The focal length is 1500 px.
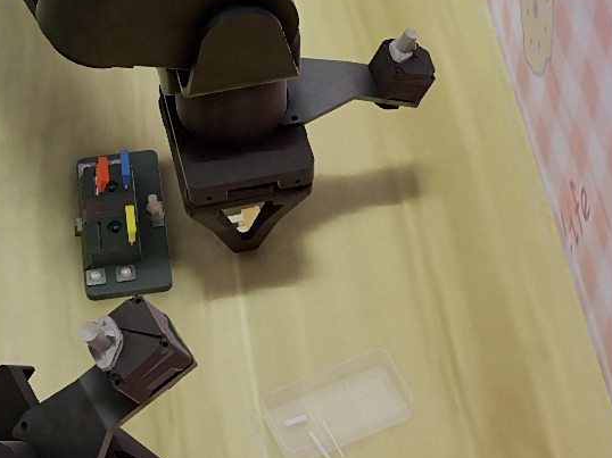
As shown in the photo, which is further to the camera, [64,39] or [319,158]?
[319,158]

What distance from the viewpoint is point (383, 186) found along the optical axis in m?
0.86

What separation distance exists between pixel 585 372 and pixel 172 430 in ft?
0.71

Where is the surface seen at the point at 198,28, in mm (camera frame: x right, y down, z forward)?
(-49, -91, 680)

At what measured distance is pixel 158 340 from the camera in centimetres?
50.9

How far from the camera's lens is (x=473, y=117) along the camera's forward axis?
89.6 centimetres

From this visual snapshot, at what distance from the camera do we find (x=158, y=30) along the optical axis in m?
0.67

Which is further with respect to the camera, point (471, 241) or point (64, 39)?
point (471, 241)

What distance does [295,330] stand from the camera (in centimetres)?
80.7

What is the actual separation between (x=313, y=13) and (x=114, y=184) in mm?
190

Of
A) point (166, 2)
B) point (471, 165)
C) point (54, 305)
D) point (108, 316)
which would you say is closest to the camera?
point (108, 316)

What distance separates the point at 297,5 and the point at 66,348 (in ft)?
0.94

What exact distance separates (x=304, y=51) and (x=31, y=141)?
0.584 ft

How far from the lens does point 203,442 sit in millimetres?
766

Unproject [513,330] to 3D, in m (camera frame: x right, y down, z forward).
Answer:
(0.111, 0.054, 0.805)

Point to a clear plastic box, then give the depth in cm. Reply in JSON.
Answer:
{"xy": [357, 383], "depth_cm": 78.6}

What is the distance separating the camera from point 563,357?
795mm

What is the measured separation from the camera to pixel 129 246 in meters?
0.82
